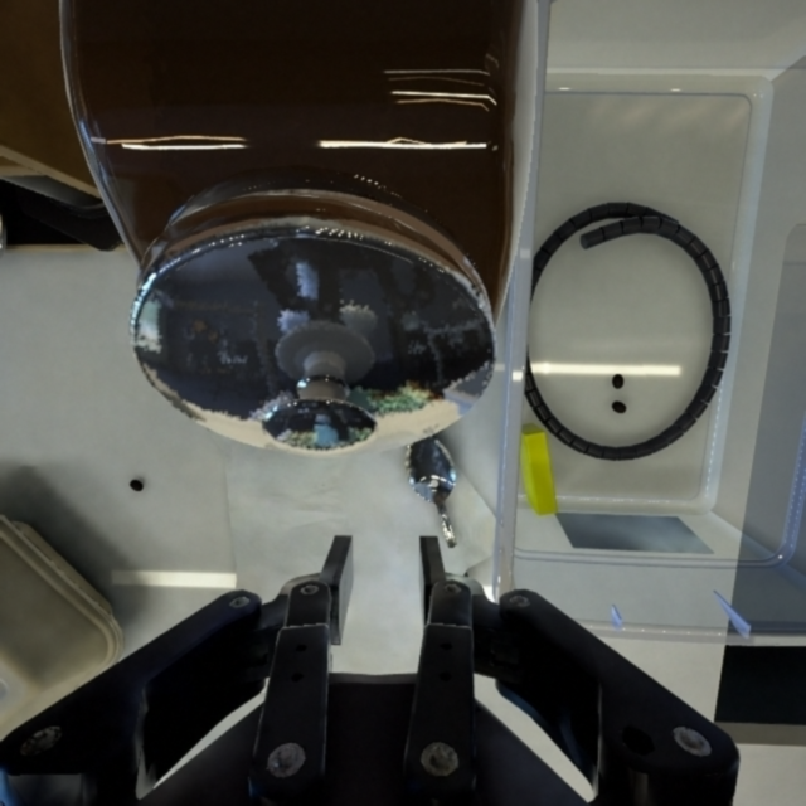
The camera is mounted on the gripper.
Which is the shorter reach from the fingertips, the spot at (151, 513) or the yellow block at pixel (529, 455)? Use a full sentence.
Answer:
Checking the spot at (151, 513) against the yellow block at pixel (529, 455), the one nearer my gripper is the yellow block at pixel (529, 455).
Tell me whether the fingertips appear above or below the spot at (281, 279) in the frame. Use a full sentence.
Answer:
In the frame, the fingertips are below the spot at (281, 279).
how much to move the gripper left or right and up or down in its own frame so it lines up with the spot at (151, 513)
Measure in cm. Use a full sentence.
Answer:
The alignment correction needed for the spot at (151, 513) in the gripper's frame is 19.0cm left and 4.7cm down.
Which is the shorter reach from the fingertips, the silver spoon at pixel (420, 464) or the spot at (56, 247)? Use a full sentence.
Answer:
Checking the silver spoon at pixel (420, 464) against the spot at (56, 247), the one nearer my gripper is the silver spoon at pixel (420, 464).
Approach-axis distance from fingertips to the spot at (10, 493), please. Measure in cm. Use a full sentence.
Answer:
Along where the gripper points, the separation between its tips and the spot at (10, 493) is 16.2cm.
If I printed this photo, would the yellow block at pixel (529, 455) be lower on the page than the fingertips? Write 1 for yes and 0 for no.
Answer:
0.
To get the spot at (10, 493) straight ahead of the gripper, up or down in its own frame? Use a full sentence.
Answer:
For pointing at the spot at (10, 493), the required vertical shift in the end effector's frame is down.
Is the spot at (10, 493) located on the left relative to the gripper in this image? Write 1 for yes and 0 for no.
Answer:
1
